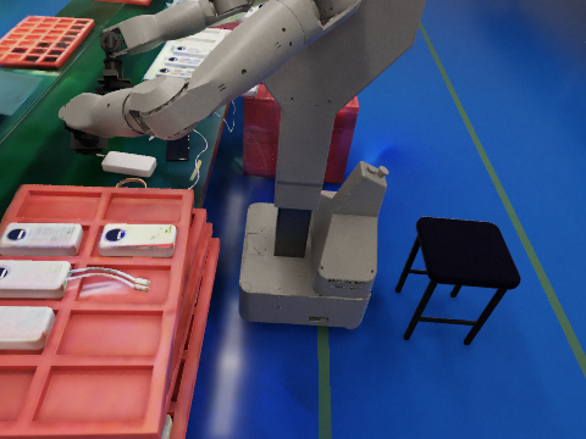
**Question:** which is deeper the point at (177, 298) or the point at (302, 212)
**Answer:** The point at (302, 212) sits farther back.

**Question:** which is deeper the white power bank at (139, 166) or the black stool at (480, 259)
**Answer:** The black stool sits farther back.

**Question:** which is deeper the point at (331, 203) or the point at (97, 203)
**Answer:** The point at (331, 203) sits farther back.

